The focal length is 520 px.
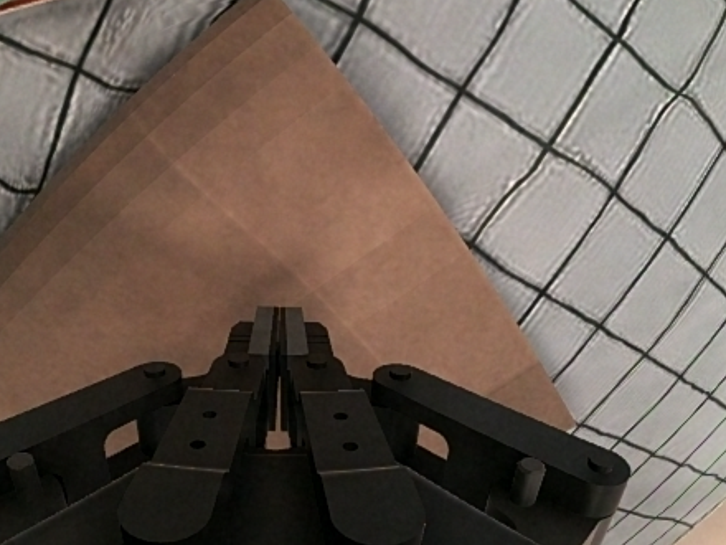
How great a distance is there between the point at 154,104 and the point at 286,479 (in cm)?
10.3

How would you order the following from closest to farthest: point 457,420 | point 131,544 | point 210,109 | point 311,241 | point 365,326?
1. point 131,544
2. point 457,420
3. point 210,109
4. point 311,241
5. point 365,326

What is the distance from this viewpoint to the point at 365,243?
6.72 inches

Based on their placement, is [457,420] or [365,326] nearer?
[457,420]

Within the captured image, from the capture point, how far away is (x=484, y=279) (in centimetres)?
18.6

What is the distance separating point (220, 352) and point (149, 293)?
38 millimetres

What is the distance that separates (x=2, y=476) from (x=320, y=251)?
0.387 feet

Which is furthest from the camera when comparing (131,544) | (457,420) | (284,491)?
(457,420)

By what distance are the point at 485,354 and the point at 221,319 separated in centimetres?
10.3

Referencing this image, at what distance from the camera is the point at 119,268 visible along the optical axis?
5.92 inches

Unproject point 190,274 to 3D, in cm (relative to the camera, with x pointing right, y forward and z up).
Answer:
(-5.5, 16.0, -0.1)

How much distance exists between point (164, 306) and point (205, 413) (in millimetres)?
92

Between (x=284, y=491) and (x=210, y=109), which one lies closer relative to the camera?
(x=284, y=491)

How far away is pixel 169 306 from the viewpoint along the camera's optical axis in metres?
0.166

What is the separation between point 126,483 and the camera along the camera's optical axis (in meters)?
0.071

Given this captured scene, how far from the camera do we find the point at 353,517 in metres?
0.059

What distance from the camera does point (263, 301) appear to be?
175 millimetres

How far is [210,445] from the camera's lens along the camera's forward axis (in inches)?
2.94

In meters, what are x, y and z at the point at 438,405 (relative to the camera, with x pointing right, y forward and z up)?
(0.015, 0.101, -0.026)

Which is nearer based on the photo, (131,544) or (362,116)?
(131,544)

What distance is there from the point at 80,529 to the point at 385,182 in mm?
127

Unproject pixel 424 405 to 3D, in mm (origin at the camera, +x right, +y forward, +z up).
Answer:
(13, 101, -26)

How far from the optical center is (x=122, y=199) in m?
0.137
